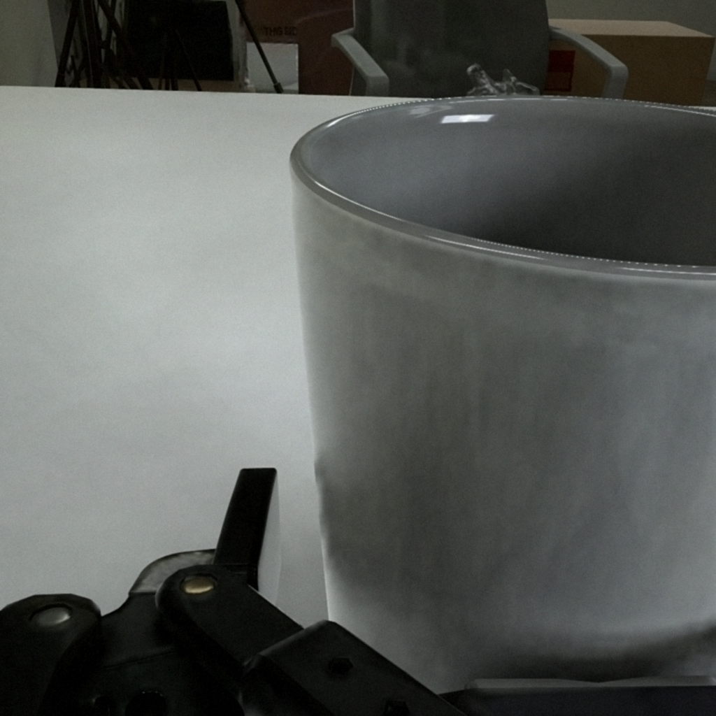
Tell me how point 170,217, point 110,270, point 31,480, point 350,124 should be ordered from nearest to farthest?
point 350,124 < point 31,480 < point 110,270 < point 170,217

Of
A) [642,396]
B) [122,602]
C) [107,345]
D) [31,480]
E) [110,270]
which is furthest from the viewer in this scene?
[110,270]

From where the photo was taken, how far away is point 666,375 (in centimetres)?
7.7

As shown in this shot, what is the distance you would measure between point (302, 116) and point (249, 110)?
54 mm

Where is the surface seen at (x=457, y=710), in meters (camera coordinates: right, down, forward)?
(0.010, 0.036, 0.081)

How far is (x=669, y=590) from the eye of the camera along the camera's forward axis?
3.66 inches

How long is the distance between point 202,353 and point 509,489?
24.9 cm

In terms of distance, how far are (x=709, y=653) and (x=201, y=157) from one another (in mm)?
545

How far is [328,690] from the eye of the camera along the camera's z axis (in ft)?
0.274

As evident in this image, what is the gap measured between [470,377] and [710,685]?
4.9 centimetres

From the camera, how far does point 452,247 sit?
0.256 feet

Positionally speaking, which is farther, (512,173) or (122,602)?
(122,602)

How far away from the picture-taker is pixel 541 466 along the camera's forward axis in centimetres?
8.5

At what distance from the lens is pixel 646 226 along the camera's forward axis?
146 millimetres

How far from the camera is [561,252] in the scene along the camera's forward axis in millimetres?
154

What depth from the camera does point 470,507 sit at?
92mm

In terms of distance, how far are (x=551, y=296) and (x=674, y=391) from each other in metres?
0.016

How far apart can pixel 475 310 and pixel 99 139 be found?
2.023 ft

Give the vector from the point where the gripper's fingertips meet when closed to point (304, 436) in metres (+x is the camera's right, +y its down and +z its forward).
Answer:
(-0.045, 0.001, 0.103)

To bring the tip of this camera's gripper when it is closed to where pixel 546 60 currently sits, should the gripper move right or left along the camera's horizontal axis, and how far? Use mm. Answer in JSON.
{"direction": "right", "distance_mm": 417}

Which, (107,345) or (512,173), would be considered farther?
(107,345)

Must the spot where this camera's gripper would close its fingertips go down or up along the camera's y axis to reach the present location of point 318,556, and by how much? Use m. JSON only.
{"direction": "down", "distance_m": 0.029}

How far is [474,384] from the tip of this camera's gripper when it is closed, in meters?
0.090

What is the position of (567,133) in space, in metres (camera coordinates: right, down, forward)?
(0.038, -0.041, 0.144)

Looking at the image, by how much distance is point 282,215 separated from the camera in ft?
1.565

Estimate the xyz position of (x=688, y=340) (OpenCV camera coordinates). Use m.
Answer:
(0.031, -0.002, 0.075)

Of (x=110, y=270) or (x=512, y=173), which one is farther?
(x=110, y=270)
